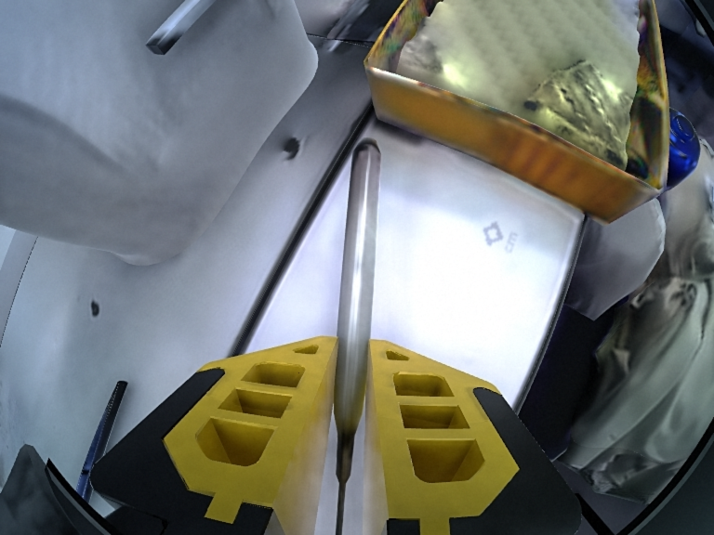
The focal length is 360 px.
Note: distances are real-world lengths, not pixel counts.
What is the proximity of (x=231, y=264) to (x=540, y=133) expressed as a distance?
131 millimetres

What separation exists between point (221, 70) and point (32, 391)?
0.218m

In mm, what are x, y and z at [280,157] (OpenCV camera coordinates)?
(-35, -51, 156)

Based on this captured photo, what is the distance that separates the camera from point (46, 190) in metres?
0.074

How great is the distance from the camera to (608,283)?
199 mm

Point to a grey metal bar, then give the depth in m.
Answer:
(167, 33), 0.065 m

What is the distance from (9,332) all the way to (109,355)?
11.7cm

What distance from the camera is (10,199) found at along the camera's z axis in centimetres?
6.6

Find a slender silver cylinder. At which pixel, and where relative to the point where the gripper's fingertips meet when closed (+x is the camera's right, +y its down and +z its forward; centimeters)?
(363, 181), offset (0.3, -4.9, 0.7)

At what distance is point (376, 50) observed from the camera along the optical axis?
0.121 meters

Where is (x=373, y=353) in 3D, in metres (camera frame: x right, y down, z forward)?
(0.004, 0.020, 0.082)

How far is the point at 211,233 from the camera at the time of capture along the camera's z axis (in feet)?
0.496

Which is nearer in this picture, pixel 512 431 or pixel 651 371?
pixel 512 431

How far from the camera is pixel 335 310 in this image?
0.137m

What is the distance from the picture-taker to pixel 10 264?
17.3 centimetres

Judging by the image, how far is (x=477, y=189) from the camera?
14.1cm

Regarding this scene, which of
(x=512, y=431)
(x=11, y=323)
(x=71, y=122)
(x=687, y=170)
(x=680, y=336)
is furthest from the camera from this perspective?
(x=680, y=336)

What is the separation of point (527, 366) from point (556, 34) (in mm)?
150
